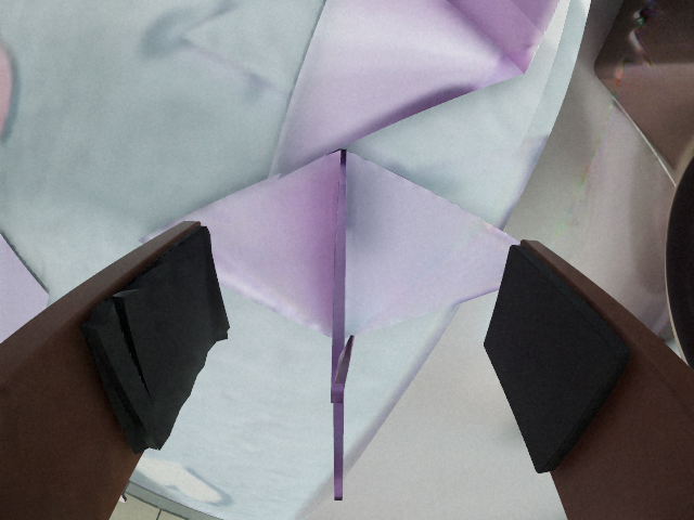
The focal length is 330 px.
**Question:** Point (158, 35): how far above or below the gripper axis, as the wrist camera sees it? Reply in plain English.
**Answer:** Relative to where the jaws point in the wrist view, point (158, 35) is 6.7cm up.

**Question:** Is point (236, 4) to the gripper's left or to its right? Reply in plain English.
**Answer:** Point (236, 4) lies to the gripper's left.

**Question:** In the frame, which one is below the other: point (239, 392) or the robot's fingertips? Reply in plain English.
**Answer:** In the frame, point (239, 392) is below the robot's fingertips.

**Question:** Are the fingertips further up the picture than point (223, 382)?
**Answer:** Yes.

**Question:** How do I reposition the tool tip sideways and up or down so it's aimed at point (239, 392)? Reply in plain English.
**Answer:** The end effector points straight at point (239, 392) after shifting 5.0cm to the left and 7.2cm down.

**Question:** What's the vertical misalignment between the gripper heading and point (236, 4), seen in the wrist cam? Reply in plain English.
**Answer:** Relative to where the jaws point in the wrist view, point (236, 4) is 7.1cm up.

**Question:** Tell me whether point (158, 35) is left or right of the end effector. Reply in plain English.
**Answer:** To grasp point (158, 35), the jaws have to slide left.

